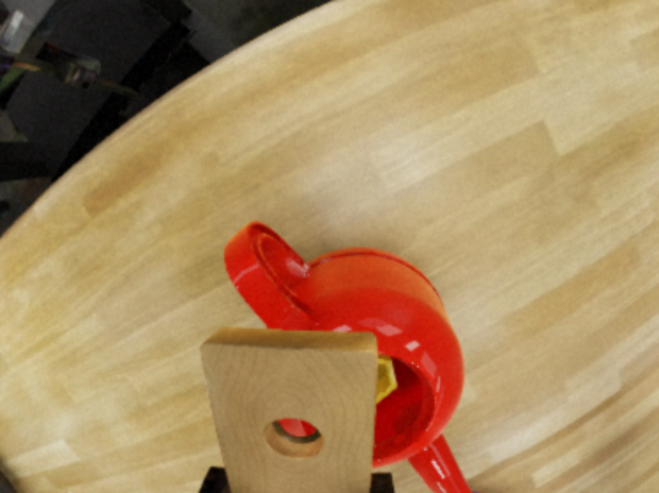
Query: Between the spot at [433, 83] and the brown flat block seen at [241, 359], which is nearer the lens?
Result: brown flat block seen at [241, 359]
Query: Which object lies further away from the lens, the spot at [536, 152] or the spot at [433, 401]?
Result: spot at [536, 152]
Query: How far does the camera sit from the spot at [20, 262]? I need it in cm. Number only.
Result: 22.8
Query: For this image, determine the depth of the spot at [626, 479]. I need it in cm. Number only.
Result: 27.3
